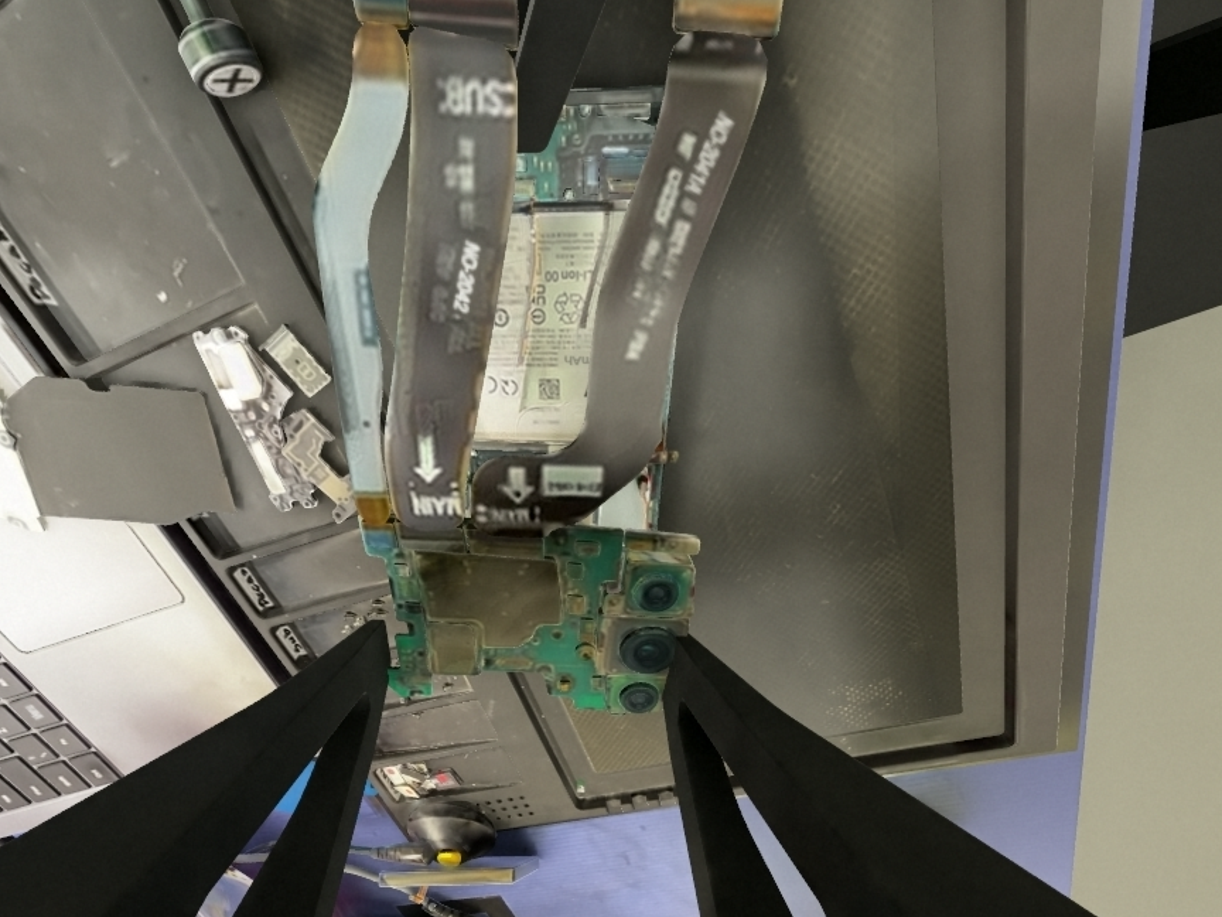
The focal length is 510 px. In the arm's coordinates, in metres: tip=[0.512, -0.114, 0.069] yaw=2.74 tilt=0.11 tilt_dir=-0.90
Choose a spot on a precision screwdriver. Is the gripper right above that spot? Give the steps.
Precision screwdriver: pixel (225, 50)
Where the gripper would land: (551, 502)
Offset right in the picture ≈ -0.080 m
Offset up in the picture ≈ 0.115 m
Picture right, in the arm's axes = (cos(yaw), sin(yaw)) = (cos(2.74), sin(2.74)) = (-0.920, 0.391)
Picture up, in the arm's axes = (-sin(yaw), cos(yaw)) = (-0.391, -0.920)
Move = offset right × picture right + offset up × picture up = -0.080 × (-0.920, 0.391) + 0.115 × (-0.391, -0.920) = (0.029, -0.137) m
New position = tip + move = (0.512, -0.114) + (0.029, -0.137) = (0.541, -0.251) m
Length of the move = √(0.029² + (-0.137)²) = 0.140 m
Lined up (within 0.02 m)? 0.140 ≥ 0.02, so no
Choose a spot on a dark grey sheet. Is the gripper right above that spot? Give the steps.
Dark grey sheet: pixel (125, 442)
Where the gripper would land: (551, 502)
Offset right in the picture ≈ -0.148 m
Offset up in the picture ≈ 0.012 m
Picture right, in the arm's axes = (cos(yaw), sin(yaw)) = (cos(2.74), sin(2.74)) = (-0.920, 0.391)
Picture up, in the arm's axes = (-sin(yaw), cos(yaw)) = (-0.391, -0.920)
Move = offset right × picture right + offset up × picture up = -0.148 × (-0.920, 0.391) + 0.012 × (-0.391, -0.920) = (0.131, -0.069) m
New position = tip + move = (0.512, -0.114) + (0.131, -0.069) = (0.643, -0.183) m
Length of the move = √(0.131² + (-0.069)²) = 0.148 m
Lined up (within 0.02 m)? 0.148 ≥ 0.02, so no
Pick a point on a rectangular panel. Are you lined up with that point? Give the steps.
Rectangular panel: pixel (509, 875)
Where the gripper would land: (551, 502)
Offset right in the picture ≈ -0.008 m
Offset up in the picture ≈ -0.176 m
Picture right, in the arm's axes = (cos(yaw), sin(yaw)) = (cos(2.74), sin(2.74)) = (-0.920, 0.391)
Picture up, in the arm's axes = (-sin(yaw), cos(yaw)) = (-0.391, -0.920)
Move = offset right × picture right + offset up × picture up = -0.008 × (-0.920, 0.391) + (-0.176) × (-0.391, -0.920) = (0.076, 0.159) m
New position = tip + move = (0.512, -0.114) + (0.076, 0.159) = (0.588, 0.045) m
Length of the move = √(0.076² + 0.159²) = 0.176 m
Lined up (within 0.02 m)? 0.176 ≥ 0.02, so no
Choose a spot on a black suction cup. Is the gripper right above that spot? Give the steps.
Black suction cup: pixel (447, 832)
Where the gripper would land: (551, 502)
Offset right in the picture ≈ -0.040 m
Offset up in the picture ≈ -0.172 m
Picture right, in the arm's axes = (cos(yaw), sin(yaw)) = (cos(2.74), sin(2.74)) = (-0.920, 0.391)
Picture up, in the arm's axes = (-sin(yaw), cos(yaw)) = (-0.391, -0.920)
Move = offset right × picture right + offset up × picture up = -0.040 × (-0.920, 0.391) + (-0.172) × (-0.391, -0.920) = (0.104, 0.143) m
New position = tip + move = (0.512, -0.114) + (0.104, 0.143) = (0.616, 0.029) m
Length of the move = √(0.104² + 0.143²) = 0.177 m
Lined up (within 0.02 m)? 0.177 ≥ 0.02, so no
